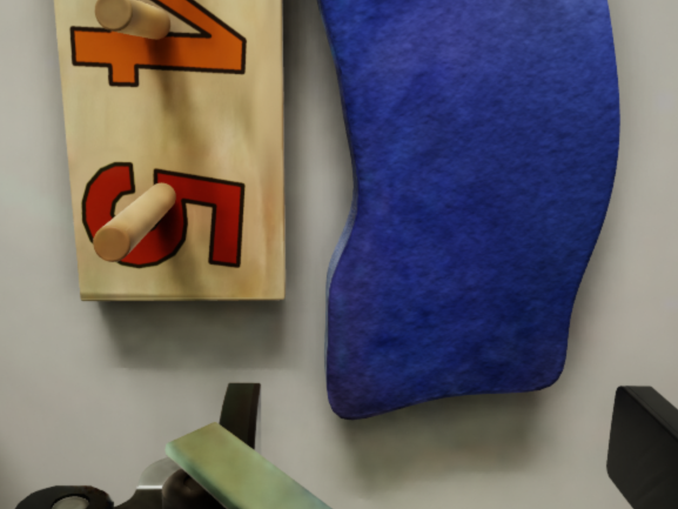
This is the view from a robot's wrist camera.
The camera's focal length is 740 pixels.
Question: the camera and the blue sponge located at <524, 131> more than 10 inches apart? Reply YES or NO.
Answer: NO.

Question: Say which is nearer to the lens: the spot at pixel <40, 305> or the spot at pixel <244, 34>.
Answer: The spot at pixel <244, 34> is nearer.

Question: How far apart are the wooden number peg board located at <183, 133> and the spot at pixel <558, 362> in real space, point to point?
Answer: Just about 4.4 inches.

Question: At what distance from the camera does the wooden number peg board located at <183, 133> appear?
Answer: 7.0 inches, roughly.

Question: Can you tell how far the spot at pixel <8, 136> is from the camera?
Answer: Looks like 7.4 inches.

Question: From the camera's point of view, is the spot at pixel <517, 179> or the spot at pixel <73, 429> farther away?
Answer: The spot at pixel <73, 429>, I'd say.

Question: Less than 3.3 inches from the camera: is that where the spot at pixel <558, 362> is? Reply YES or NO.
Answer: NO.

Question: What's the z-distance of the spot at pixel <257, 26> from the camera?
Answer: The spot at pixel <257, 26> sits about 6.8 inches away.

